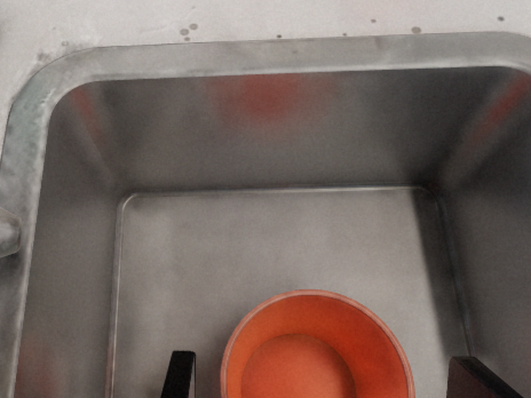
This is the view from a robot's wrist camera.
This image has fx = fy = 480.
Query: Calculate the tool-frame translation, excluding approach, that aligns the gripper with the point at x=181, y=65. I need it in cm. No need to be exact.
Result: left 5; up 10
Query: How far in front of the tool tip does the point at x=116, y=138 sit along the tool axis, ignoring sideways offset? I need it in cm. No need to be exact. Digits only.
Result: 3
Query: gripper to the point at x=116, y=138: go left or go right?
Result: left
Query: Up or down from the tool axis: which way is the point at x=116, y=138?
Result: up
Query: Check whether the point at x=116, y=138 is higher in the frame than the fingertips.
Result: yes
